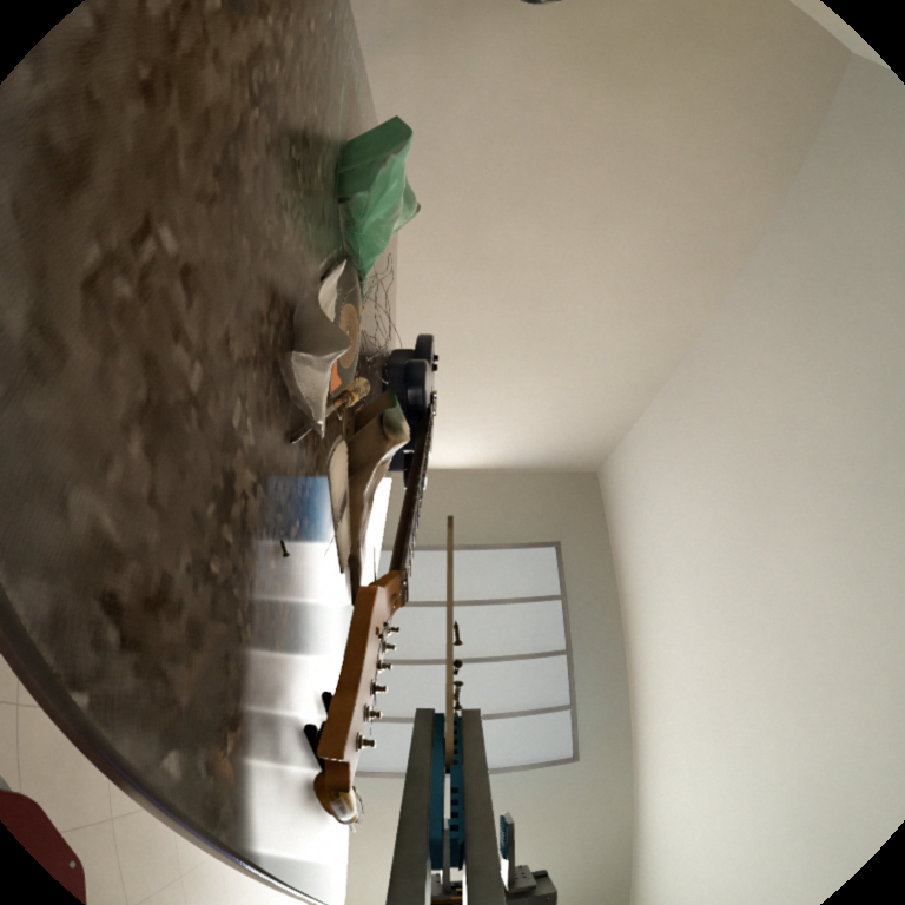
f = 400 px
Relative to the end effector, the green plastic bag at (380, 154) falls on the left.
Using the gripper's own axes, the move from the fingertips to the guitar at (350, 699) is 56mm left, 60mm down and 78mm forward.
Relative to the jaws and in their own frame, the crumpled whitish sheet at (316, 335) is 75mm left, 140mm up and 124mm forward.
